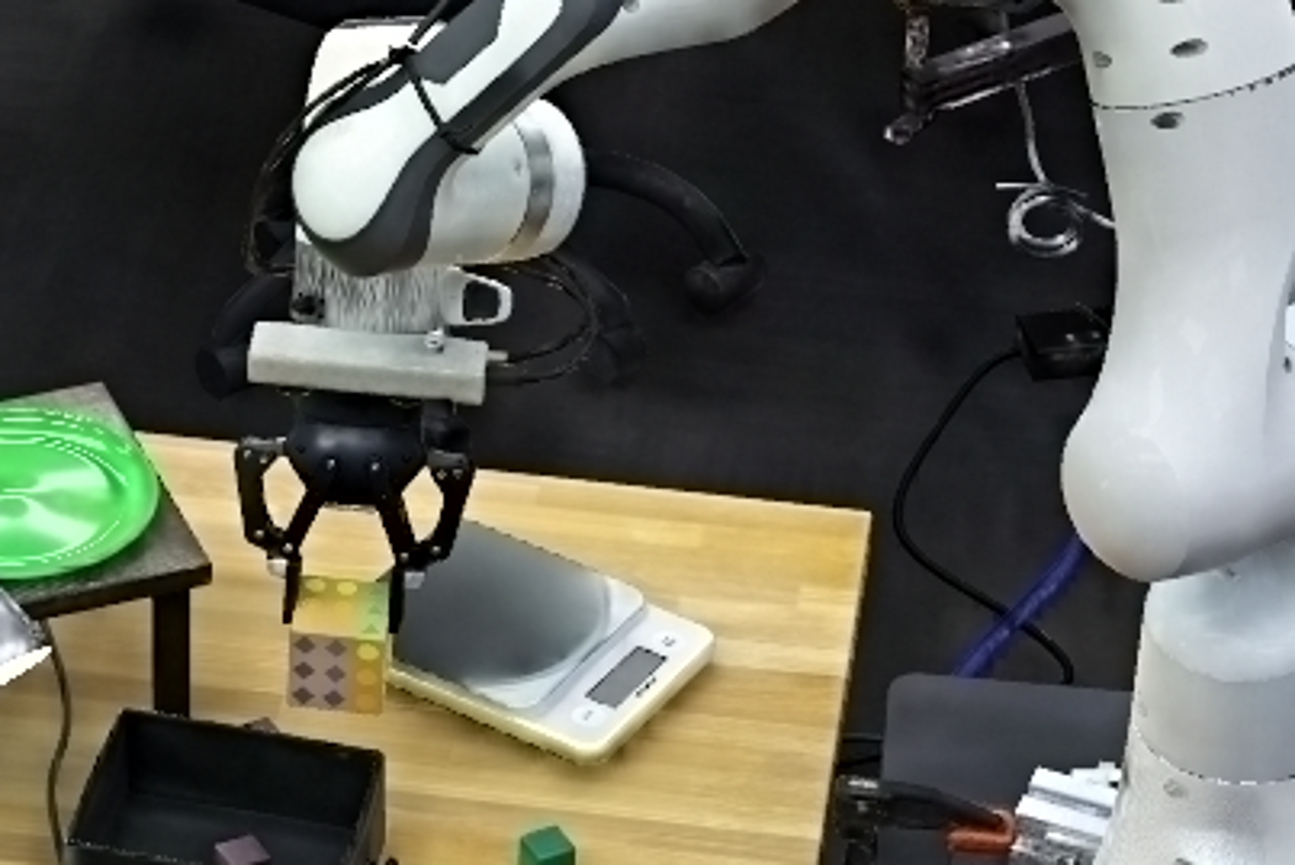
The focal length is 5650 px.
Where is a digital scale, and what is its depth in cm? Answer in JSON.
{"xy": [512, 673], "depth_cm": 345.5}
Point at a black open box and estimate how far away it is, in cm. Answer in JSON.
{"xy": [326, 811], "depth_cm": 335.8}
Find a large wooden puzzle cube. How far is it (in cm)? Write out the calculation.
Location: (335, 619)
Edges: (333, 710), (348, 579)
Apparent size = √((348 - 333)² + (710 - 579)²) = 132 px
Real size ≈ 7.7 cm
Distance = focal length · real size / apparent size = 5650 · 7.7 / 132 = 329.6 cm
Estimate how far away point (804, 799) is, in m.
3.401
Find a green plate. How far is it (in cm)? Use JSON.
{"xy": [24, 509], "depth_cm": 337.2}
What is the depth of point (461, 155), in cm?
306.4
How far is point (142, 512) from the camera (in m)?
3.369
